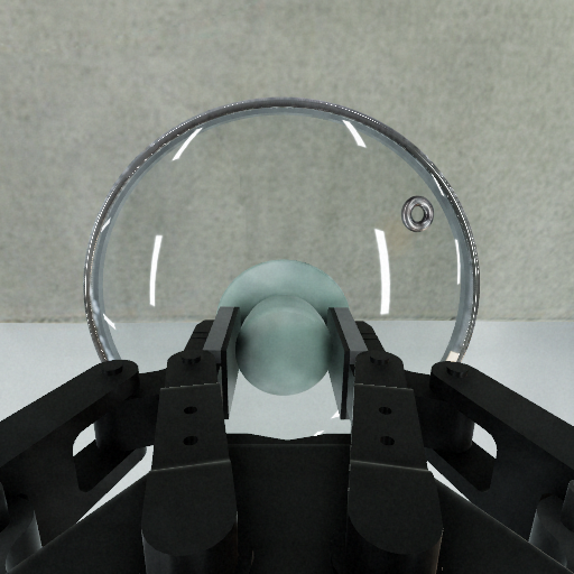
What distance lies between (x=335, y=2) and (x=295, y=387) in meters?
0.215

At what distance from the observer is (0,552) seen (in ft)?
0.222

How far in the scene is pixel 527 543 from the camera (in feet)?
0.209

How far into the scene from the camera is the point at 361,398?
8.7cm

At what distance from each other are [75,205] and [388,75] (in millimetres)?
206

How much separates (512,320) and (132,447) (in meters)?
0.287

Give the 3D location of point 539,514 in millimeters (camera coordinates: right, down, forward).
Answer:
(44, 39, 76)

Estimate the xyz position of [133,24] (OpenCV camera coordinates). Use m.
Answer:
(-0.085, -0.146, 0.243)

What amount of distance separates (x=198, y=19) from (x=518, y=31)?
0.180 metres

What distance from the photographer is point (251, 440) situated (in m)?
0.085

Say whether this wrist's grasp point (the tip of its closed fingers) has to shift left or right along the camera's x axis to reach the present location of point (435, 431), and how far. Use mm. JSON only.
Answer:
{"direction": "right", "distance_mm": 38}

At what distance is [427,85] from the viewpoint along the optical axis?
0.845 feet

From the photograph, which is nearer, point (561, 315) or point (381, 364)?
point (381, 364)

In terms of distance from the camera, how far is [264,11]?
0.797 feet

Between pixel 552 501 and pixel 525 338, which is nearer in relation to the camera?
pixel 552 501

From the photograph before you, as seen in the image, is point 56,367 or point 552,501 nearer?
point 552,501

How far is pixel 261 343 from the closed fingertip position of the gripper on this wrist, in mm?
15

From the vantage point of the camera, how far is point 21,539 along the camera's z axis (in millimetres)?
71

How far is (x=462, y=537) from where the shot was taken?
6.4 cm

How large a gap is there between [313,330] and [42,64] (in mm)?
231

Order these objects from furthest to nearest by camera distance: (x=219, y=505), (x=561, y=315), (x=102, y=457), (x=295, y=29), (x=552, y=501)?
1. (x=561, y=315)
2. (x=295, y=29)
3. (x=102, y=457)
4. (x=552, y=501)
5. (x=219, y=505)

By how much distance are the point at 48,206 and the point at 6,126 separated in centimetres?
5.0

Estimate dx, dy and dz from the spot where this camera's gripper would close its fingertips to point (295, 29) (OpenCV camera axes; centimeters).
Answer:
(0.6, -16.2, 9.4)

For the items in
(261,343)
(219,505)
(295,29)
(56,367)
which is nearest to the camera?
(219,505)

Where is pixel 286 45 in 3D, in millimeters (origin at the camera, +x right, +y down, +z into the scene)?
(0, -137, 249)

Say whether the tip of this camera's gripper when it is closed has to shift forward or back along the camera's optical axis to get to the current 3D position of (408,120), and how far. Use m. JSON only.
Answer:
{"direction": "forward", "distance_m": 0.112}

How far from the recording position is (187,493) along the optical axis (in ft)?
0.196
